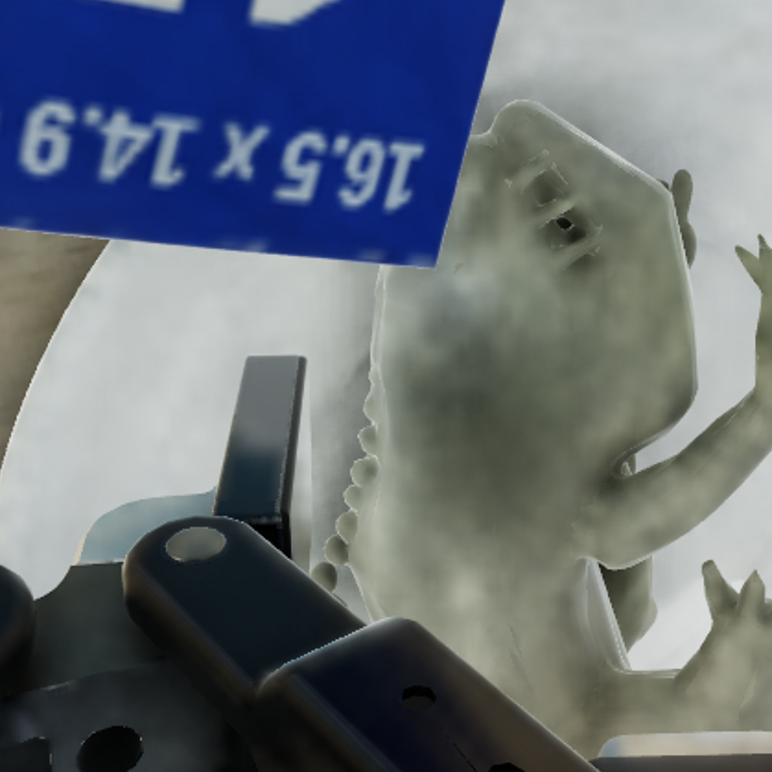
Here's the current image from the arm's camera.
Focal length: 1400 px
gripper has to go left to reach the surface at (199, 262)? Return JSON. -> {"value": true}
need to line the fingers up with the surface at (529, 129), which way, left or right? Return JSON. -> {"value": "left"}
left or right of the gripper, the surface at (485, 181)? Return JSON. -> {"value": "left"}
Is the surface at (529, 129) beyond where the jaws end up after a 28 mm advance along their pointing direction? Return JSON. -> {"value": false}
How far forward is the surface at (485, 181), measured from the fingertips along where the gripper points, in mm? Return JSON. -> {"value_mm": 9}
